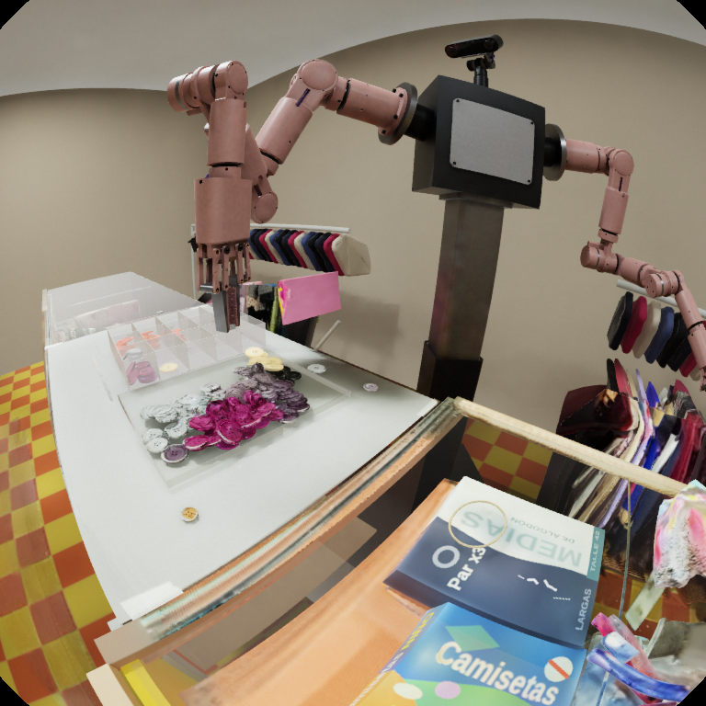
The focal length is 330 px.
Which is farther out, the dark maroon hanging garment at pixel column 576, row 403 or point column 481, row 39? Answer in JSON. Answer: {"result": "dark maroon hanging garment at pixel column 576, row 403"}
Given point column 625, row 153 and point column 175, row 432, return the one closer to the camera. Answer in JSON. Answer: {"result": "point column 175, row 432"}
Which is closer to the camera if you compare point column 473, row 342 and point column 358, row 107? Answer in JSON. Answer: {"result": "point column 358, row 107"}
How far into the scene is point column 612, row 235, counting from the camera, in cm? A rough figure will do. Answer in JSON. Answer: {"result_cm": 68}
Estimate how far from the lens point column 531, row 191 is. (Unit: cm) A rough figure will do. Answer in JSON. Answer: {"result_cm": 65}
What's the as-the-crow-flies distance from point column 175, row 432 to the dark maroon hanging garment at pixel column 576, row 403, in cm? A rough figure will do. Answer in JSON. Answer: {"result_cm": 138}
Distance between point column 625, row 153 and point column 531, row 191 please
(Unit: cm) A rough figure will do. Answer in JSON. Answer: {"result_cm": 35}
